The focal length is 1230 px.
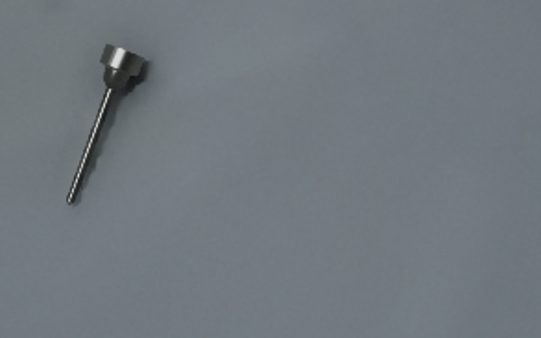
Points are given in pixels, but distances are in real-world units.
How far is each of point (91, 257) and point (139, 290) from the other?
1.3 cm

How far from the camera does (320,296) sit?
0.816ft

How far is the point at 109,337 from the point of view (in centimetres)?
25.3

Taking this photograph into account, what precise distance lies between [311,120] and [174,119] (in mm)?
29

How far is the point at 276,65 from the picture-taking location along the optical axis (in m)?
0.26

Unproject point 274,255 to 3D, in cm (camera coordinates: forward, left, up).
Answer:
(25.1, -0.1, -1.8)

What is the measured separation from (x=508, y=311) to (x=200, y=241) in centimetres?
6.4

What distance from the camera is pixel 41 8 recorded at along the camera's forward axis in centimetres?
26.5

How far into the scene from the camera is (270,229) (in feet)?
0.83

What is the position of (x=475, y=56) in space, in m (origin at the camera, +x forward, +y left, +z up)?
(0.251, -0.041, 0.023)

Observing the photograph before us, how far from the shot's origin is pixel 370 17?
25.5 centimetres

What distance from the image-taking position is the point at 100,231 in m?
0.26

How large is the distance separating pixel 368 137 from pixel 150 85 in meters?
0.05

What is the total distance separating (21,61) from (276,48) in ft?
0.18

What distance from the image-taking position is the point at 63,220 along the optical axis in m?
0.26

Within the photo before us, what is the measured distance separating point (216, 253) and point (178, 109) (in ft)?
0.10

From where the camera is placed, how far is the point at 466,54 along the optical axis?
0.25 metres

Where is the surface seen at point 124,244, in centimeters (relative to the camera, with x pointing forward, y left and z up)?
(25.5, 3.0, -1.6)
